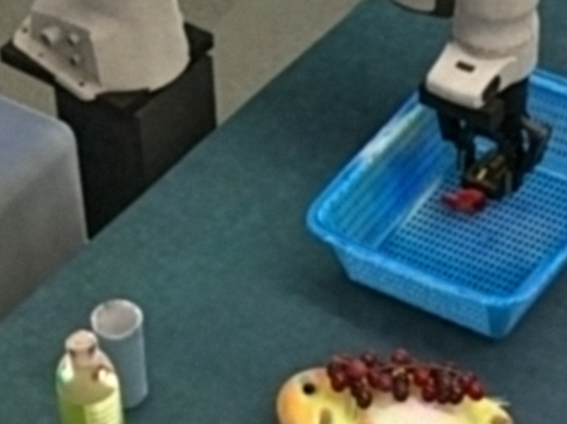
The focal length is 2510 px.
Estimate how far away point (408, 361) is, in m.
2.533
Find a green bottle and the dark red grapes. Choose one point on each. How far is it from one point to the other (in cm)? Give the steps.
Green bottle: pixel (81, 412), depth: about 251.1 cm
Dark red grapes: pixel (443, 382), depth: about 251.0 cm
Difference in the image plane: about 36.3 cm
Depth difference = 251.1 - 251.0 = 0.1 cm
Distance = sqrt(difference in the image plane^2 + depth difference^2) = sqrt(36.3^2 + 0.1^2) = 36.3 cm
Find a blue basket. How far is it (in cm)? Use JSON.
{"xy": [321, 222], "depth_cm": 269.4}
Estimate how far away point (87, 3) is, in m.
2.976
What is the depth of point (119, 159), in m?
3.102
